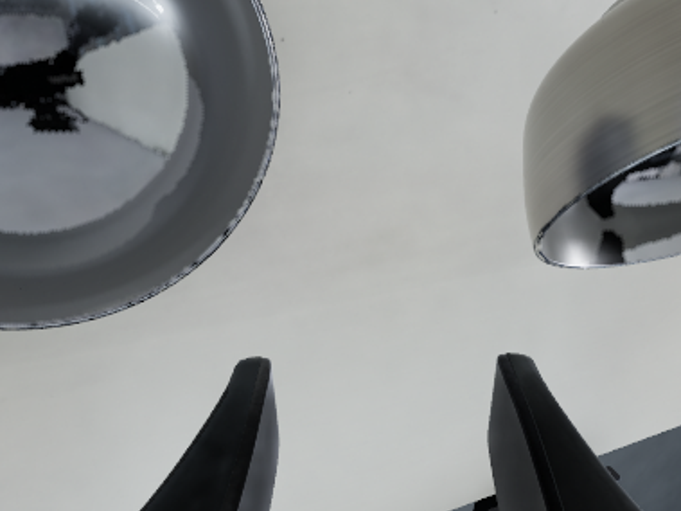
Q: Now find how far pixel column 627, row 137 is from pixel column 159, row 389. (in centimeters) A rough figure will do. Format: JSON
A: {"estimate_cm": 25}
Q: Which lies at a shorter distance from the camera: pixel column 76, row 98 or pixel column 521, row 366? Format: JSON
A: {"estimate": "pixel column 521, row 366"}
Q: How far apart, point to point, are pixel column 76, row 98 and pixel column 644, row 116? (in centimeters) A rough figure will do. Format: JSON
A: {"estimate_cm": 19}
Q: Give the depth of pixel column 159, row 389 relative to the camera. (in centimeters) A rough figure will do. Format: JSON
A: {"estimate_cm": 34}
